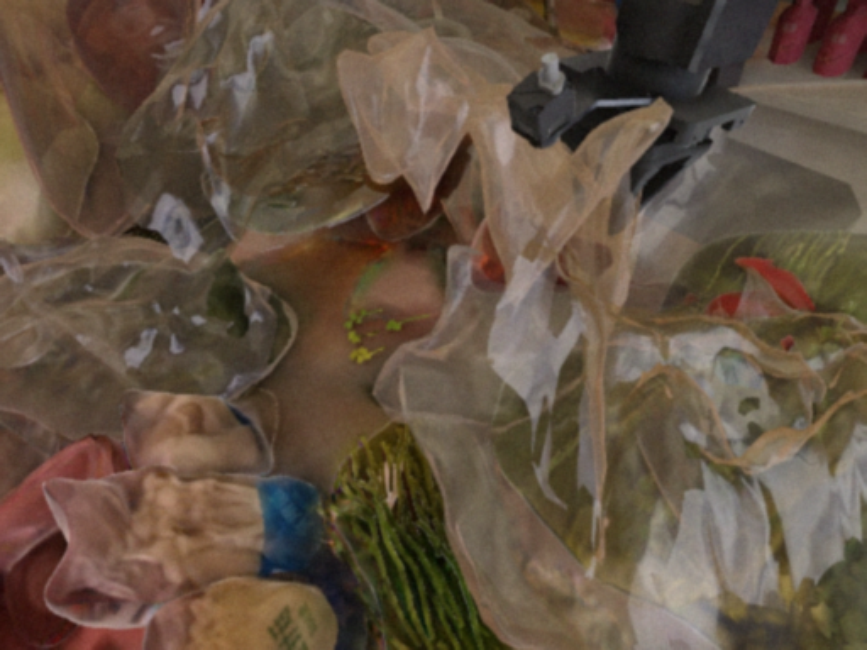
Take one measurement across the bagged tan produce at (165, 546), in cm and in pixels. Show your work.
Physical size ~ 19.9 cm
Edges: (67, 548), (319, 544)
Apparent size = sqrt((319 - 67)**2 + (548 - 544)**2) = 252 px
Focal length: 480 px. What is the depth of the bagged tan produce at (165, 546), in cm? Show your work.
Distance from the camera = focal length * physical size / apparent size = 480 * 19.9 / 252 = 37.9 cm
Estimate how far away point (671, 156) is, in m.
0.284
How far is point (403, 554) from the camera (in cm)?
38.4
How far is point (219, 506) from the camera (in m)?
0.420
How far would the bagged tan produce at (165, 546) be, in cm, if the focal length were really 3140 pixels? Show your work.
Distance from the camera = focal length * physical size / apparent size = 3140 * 19.9 / 252 = 248.0 cm
